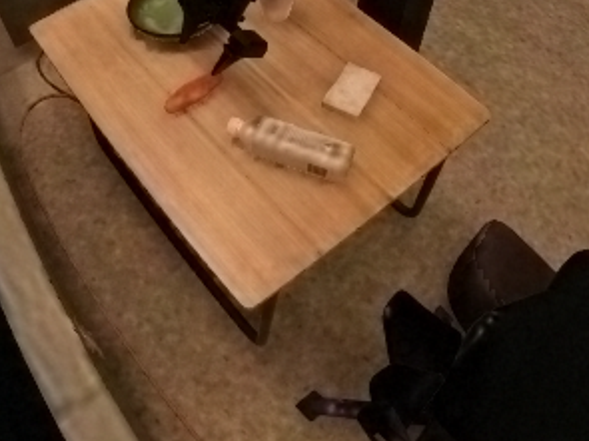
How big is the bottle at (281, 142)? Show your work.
True size ~ 19.7 cm
Opposite edges: (236, 127), (351, 165)
Apparent size = sqrt((351 - 236)**2 + (165 - 127)**2) = 121 px
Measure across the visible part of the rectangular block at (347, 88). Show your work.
True size ~ 7.1 cm
Opposite edges: (335, 82), (369, 101)
Apparent size = sqrt((369 - 335)**2 + (101 - 82)**2) = 39 px
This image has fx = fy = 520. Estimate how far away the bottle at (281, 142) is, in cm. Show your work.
Depth = focal length * true size / apparent size = 520 * 19.7 / 121 = 84.7 cm
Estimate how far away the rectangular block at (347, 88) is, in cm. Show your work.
Depth = focal length * true size / apparent size = 520 * 7.1 / 39 = 94.7 cm
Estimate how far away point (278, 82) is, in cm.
96.6
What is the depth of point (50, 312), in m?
0.735
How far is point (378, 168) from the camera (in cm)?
86.0
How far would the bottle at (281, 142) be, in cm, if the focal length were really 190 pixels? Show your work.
Depth = focal length * true size / apparent size = 190 * 19.7 / 121 = 30.9 cm
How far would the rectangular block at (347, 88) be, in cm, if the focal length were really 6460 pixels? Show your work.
Depth = focal length * true size / apparent size = 6460 * 7.1 / 39 = 1176.1 cm
